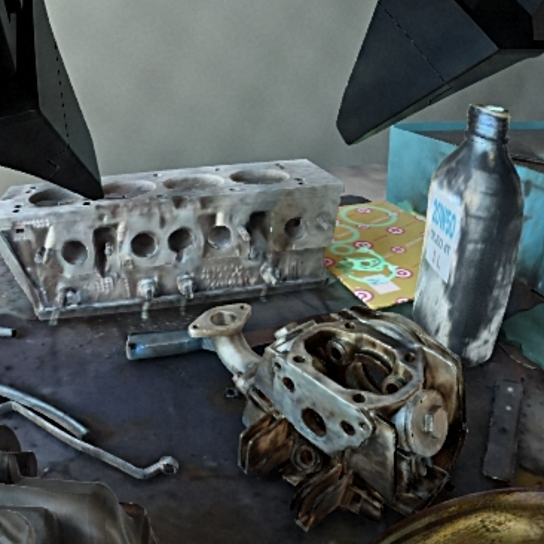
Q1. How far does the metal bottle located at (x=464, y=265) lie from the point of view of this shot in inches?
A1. The distance from the camera to the metal bottle located at (x=464, y=265) is 13.6 inches.

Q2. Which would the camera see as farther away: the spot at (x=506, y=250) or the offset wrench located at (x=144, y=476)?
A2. Comparing how far the spot at (x=506, y=250) and the offset wrench located at (x=144, y=476) are from the camera, the farther is the spot at (x=506, y=250).

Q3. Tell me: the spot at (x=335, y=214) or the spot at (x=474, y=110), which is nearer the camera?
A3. Between the spot at (x=335, y=214) and the spot at (x=474, y=110), the one that comes first in depth is the spot at (x=474, y=110).

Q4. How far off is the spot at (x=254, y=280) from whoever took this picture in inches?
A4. From where the picture was taken, the spot at (x=254, y=280) is about 19.9 inches away.

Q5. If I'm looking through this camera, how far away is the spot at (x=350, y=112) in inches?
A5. The distance from the camera to the spot at (x=350, y=112) is 5.9 inches.

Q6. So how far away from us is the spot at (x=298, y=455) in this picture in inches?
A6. The spot at (x=298, y=455) sits 11.1 inches from the camera.

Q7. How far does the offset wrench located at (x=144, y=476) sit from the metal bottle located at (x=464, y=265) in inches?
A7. Measured in 3D, the distance from the metal bottle located at (x=464, y=265) to the offset wrench located at (x=144, y=476) is 11.2 inches.

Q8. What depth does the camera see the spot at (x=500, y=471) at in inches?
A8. From where the picture was taken, the spot at (x=500, y=471) is about 11.0 inches away.

